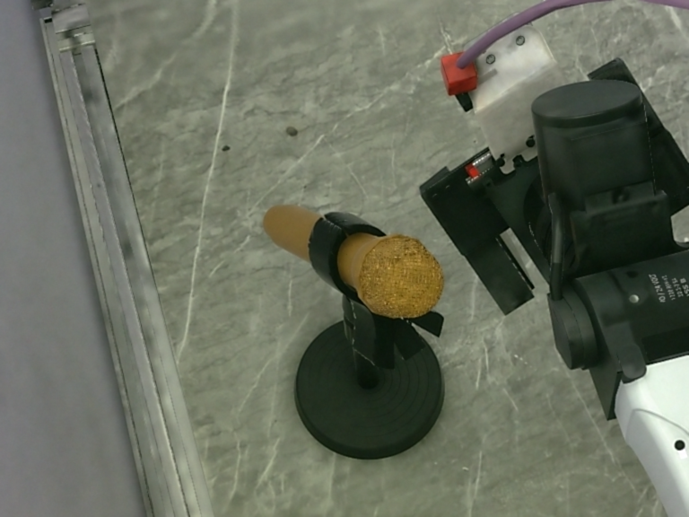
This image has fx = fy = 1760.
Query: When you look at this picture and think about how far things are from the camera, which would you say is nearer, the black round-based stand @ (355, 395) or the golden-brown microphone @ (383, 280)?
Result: The golden-brown microphone
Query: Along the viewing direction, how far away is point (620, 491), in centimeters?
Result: Roughly 127 centimetres
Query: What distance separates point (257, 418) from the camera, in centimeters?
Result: Roughly 131 centimetres
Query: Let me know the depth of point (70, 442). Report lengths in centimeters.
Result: Roughly 102 centimetres
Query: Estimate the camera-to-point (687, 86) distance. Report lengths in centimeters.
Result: Roughly 141 centimetres
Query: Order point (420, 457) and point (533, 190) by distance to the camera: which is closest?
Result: Point (533, 190)
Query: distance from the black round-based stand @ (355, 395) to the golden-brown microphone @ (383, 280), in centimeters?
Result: Roughly 29 centimetres
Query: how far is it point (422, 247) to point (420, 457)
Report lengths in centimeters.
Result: Roughly 30 centimetres
